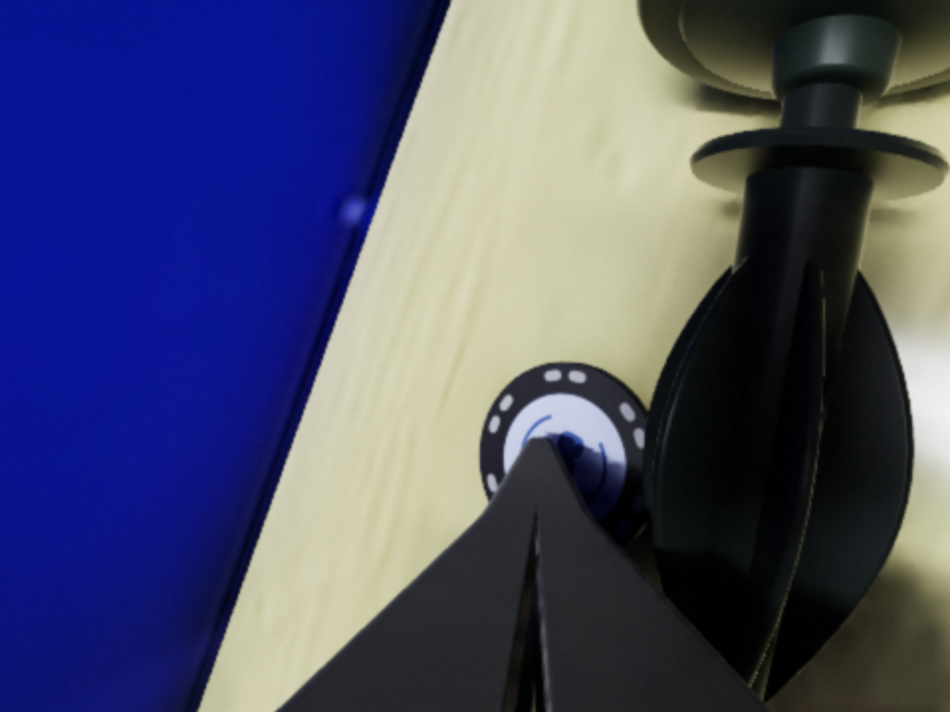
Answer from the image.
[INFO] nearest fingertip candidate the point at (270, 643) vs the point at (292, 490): The point at (292, 490).
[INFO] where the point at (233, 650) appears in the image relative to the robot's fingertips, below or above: Below.
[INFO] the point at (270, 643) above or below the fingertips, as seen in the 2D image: Below.
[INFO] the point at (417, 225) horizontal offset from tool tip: Left by 3.0 cm.
